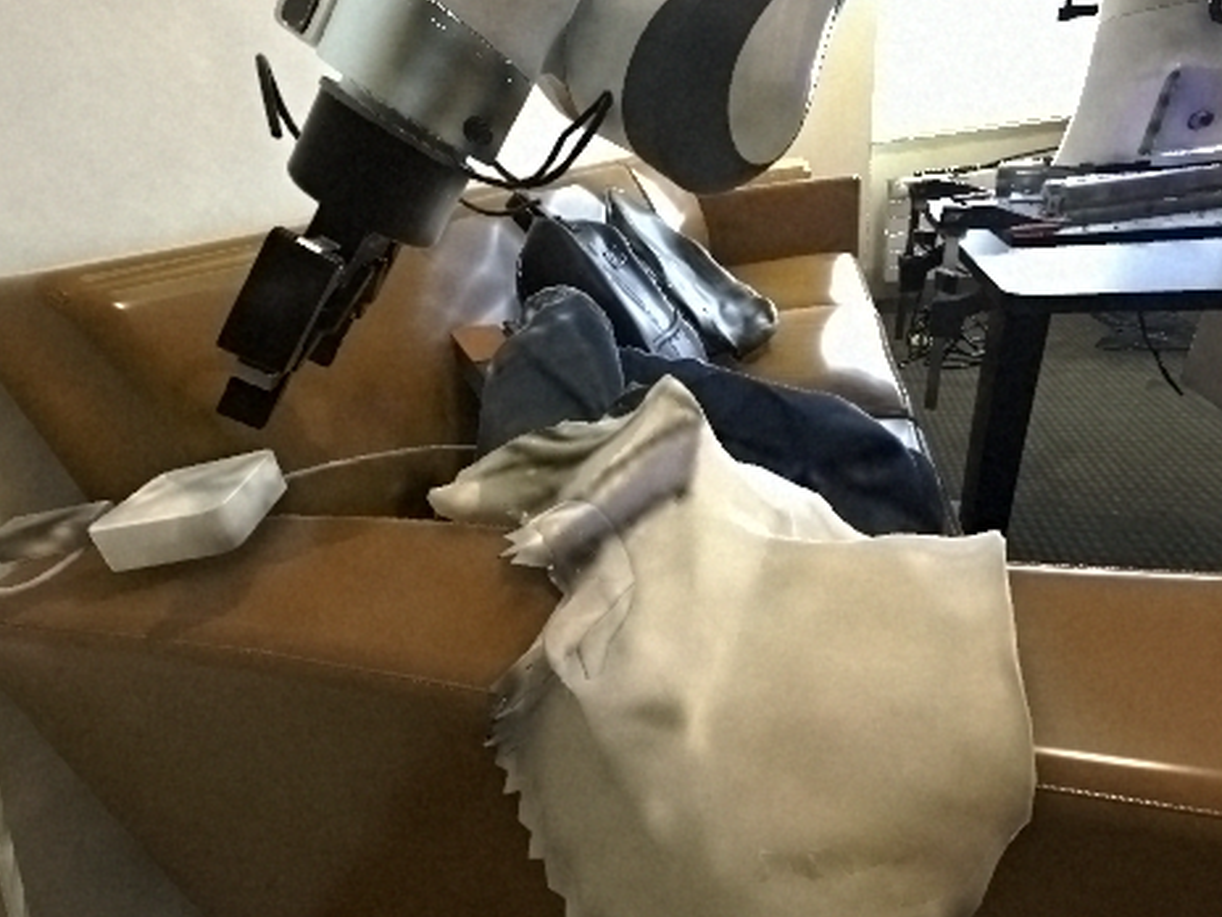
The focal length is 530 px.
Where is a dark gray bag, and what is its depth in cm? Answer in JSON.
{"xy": [683, 256], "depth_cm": 122.6}
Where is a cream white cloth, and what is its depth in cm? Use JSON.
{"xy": [699, 694], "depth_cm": 18.7}
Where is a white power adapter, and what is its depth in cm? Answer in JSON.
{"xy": [151, 523], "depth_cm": 29.8}
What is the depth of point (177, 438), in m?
0.36
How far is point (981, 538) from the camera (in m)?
0.24
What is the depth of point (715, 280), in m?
1.23
